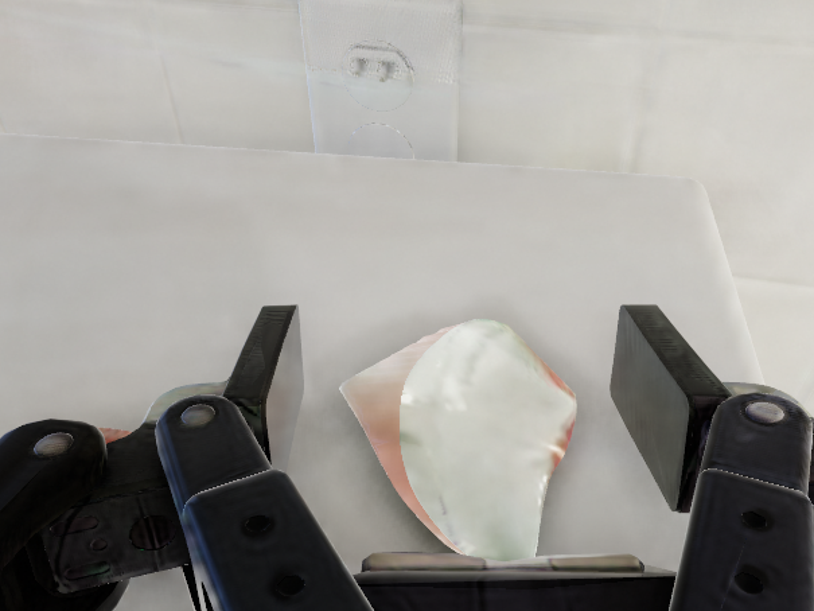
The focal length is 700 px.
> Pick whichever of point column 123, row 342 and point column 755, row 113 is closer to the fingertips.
point column 123, row 342
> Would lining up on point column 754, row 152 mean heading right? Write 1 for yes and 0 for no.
1
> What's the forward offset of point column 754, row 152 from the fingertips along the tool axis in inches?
6.2
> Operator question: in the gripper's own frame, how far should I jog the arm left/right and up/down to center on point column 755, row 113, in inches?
right: 5.1, up: 0.7
